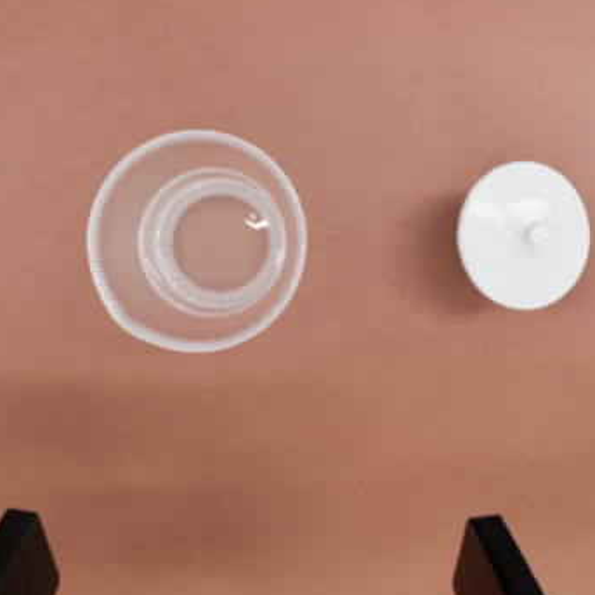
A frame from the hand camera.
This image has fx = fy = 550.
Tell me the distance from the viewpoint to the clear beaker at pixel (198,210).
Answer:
18.1 centimetres
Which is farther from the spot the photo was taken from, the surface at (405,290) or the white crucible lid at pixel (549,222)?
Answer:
the surface at (405,290)
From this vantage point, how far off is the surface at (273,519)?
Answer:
22.2 centimetres
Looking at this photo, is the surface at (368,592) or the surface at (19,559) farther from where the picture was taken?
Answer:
the surface at (368,592)
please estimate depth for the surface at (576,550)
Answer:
23.2 centimetres
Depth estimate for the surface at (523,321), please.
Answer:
21.9 centimetres
